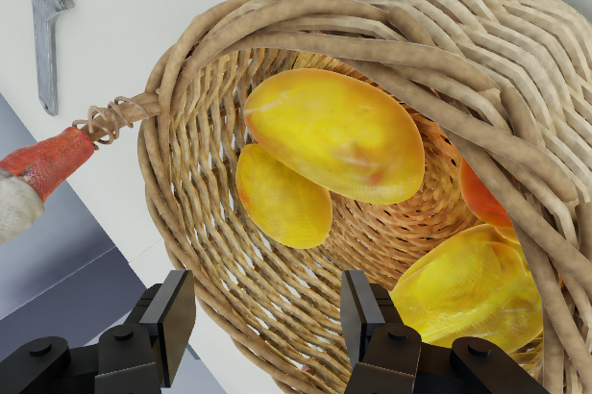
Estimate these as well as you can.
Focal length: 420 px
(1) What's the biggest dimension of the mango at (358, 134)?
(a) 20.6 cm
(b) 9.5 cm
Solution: b
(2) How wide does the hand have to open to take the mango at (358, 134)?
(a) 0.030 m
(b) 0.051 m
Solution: b
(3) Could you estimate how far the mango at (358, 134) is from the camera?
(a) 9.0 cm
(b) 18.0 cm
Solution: b
